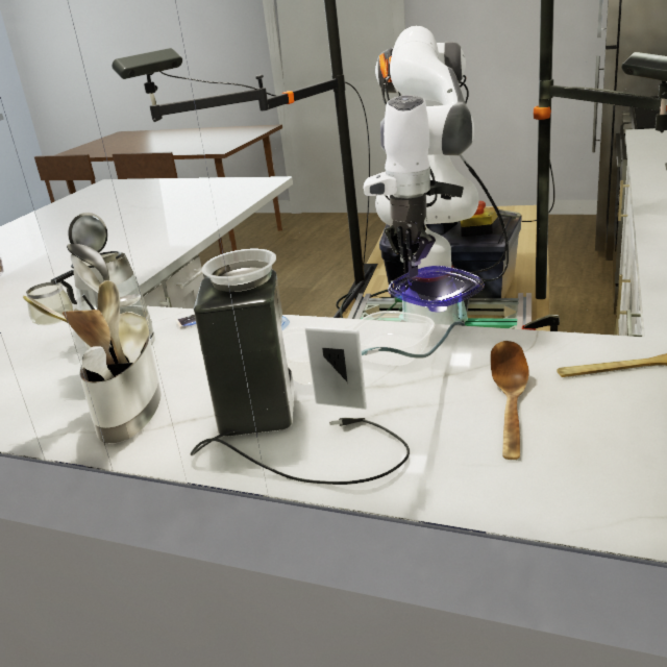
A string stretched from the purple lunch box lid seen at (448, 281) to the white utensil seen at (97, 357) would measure 0.70 meters.
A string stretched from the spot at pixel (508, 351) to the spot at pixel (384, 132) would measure 0.49 meters.
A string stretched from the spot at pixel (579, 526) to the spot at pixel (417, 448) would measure 0.30 meters.
